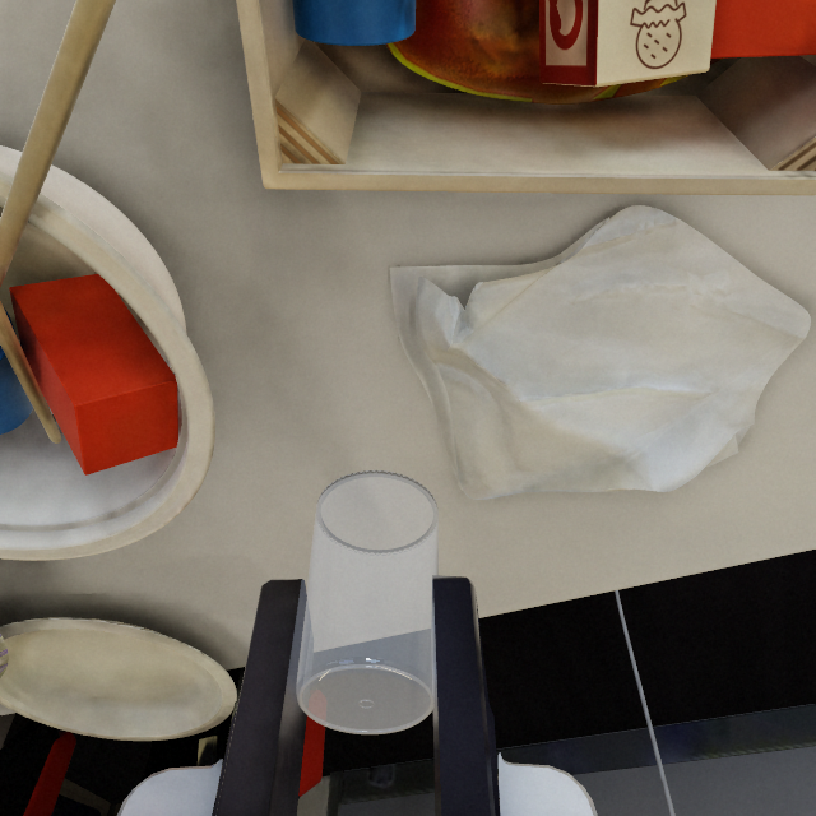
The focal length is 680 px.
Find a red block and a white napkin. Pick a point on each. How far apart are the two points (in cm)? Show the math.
Red block: pixel (101, 402), depth: about 18.7 cm
White napkin: pixel (594, 388), depth: about 25.0 cm
Gap across the image: about 15.4 cm
Depth gap = 25.0 - 18.7 = 6.3 cm
Straight-line distance = sqrt(gap across the image^2 + depth gap^2) = sqrt(15.4^2 + 6.3^2) = 16.6 cm
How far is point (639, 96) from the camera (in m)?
0.188
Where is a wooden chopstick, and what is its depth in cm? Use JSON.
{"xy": [59, 82], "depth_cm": 9.7}
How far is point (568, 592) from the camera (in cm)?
35.7
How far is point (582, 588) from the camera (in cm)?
35.5
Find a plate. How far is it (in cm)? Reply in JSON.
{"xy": [100, 667], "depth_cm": 41.1}
